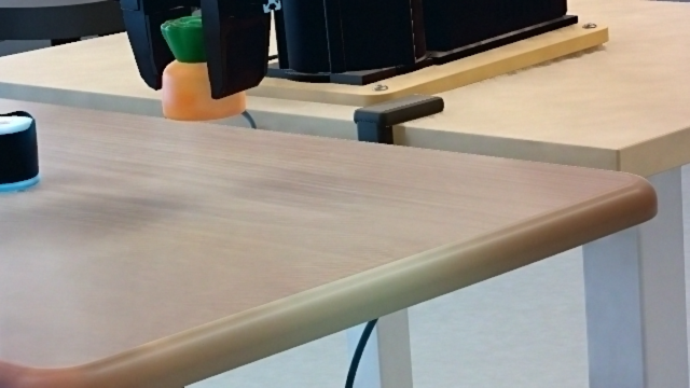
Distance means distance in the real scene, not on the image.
I'd like to know the distance between the spot at pixel (606,239) and the spot at pixel (159,47).
26.4 centimetres
From where this photo was taken, how far away is the spot at pixel (681,272)?
105.3 centimetres
Please compare the spot at pixel (313,29) and the spot at pixel (159,47) and say which is nearer to the camera.
The spot at pixel (159,47)
